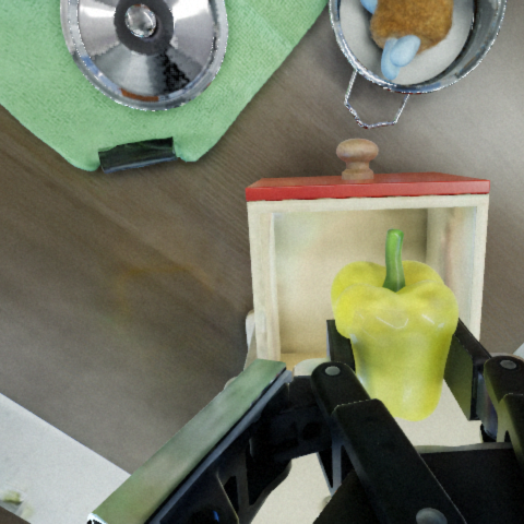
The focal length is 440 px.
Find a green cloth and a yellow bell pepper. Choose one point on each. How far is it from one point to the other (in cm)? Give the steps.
Green cloth: at (44, 95), depth ≈ 27.5 cm
Yellow bell pepper: at (393, 314), depth ≈ 14.4 cm
Offset across the image ≈ 23.0 cm
Depth offset = 27.5 - 14.4 = 13.1 cm
Total distance = √(offset across the image² + depth offset²) = √(23.0² + 13.1²) = 26.5 cm
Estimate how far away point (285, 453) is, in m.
0.118
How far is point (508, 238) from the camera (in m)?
0.313
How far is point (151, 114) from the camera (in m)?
0.281
